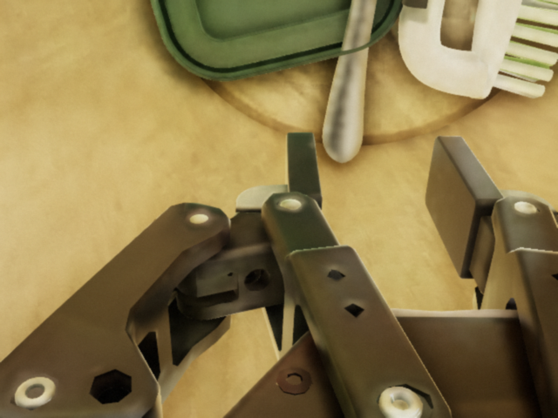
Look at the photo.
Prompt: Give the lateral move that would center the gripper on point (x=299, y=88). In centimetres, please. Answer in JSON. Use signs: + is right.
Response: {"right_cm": -1.6}

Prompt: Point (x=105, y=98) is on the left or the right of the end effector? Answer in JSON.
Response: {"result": "left"}

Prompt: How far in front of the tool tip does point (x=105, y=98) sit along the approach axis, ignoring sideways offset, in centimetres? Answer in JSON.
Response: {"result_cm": 3.3}

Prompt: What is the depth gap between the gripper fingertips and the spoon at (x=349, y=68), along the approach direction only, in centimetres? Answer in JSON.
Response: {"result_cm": 5.9}

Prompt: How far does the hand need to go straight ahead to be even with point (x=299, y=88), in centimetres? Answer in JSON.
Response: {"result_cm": 6.7}

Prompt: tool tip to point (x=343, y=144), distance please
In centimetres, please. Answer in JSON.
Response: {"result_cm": 5.6}

